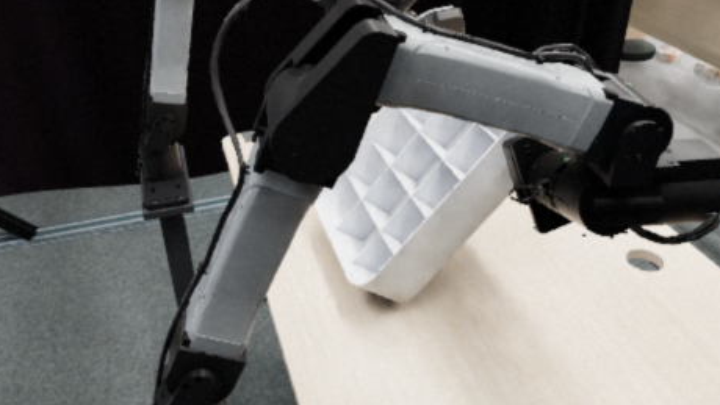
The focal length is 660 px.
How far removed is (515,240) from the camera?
3.201ft

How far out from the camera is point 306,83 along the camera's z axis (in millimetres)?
456

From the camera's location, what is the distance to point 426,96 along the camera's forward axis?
0.480 m

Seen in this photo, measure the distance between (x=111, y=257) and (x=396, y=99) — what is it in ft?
5.352

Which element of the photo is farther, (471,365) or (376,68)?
(471,365)

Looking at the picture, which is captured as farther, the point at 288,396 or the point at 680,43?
the point at 680,43

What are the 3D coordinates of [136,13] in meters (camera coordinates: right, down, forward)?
(-0.661, -0.562, 1.919)

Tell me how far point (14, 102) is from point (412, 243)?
171.0cm

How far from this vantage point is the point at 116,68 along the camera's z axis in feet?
6.465

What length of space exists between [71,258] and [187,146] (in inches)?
20.84

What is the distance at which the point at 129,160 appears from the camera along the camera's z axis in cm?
216.3

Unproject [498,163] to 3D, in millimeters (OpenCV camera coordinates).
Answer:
(156, -44, 761)

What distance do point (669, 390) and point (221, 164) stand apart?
1.763 meters

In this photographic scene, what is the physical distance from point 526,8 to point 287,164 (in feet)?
7.021

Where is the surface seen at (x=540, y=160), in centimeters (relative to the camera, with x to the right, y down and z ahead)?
(17.4, -4.1, 65.4)

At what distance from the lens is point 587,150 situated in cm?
52.3

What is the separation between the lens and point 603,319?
0.840 meters

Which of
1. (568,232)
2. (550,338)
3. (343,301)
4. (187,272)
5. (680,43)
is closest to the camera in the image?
(550,338)

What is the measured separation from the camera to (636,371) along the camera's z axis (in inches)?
30.37

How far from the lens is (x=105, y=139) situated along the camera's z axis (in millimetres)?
2126

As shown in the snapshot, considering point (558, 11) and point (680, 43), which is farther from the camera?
point (680, 43)

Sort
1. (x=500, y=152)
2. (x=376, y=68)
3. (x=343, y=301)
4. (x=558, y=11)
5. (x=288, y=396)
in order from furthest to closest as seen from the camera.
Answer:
(x=558, y=11)
(x=288, y=396)
(x=343, y=301)
(x=500, y=152)
(x=376, y=68)

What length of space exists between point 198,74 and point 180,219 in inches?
40.73
